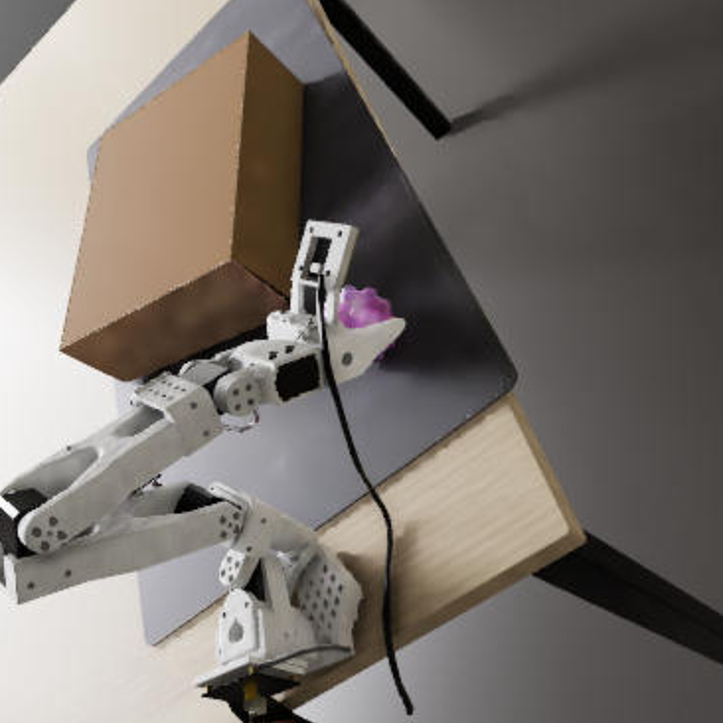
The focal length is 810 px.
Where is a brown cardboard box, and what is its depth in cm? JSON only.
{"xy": [204, 198], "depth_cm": 76.1}
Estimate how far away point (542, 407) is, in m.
1.43
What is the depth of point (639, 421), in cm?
130.7
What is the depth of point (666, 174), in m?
1.46
